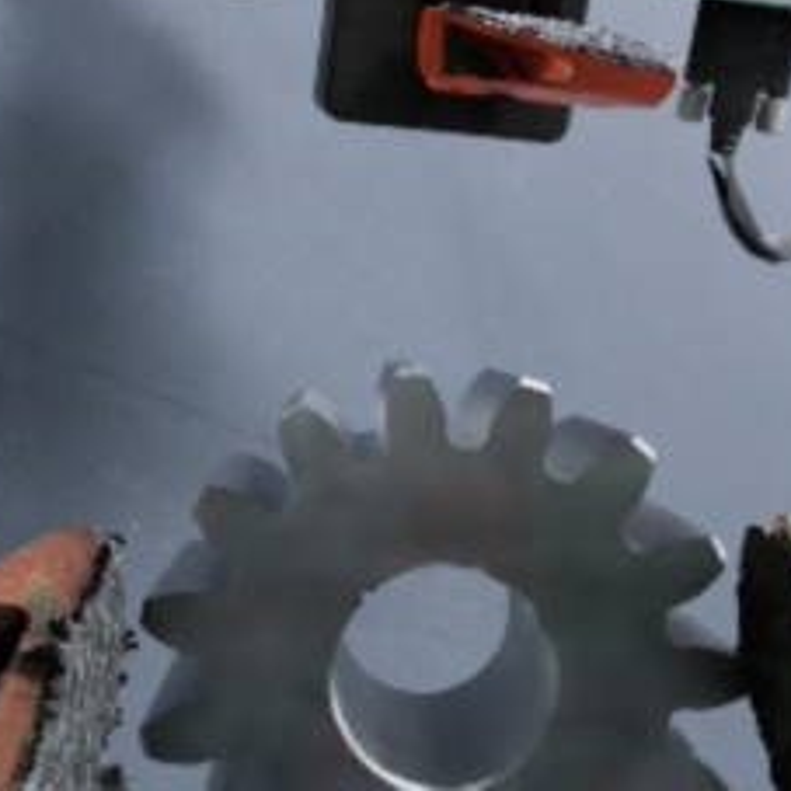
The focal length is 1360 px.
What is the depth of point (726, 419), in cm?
56.1
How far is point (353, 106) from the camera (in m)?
0.259
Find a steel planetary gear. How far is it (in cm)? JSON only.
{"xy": [573, 527], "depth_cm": 9.4}
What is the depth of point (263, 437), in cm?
39.2
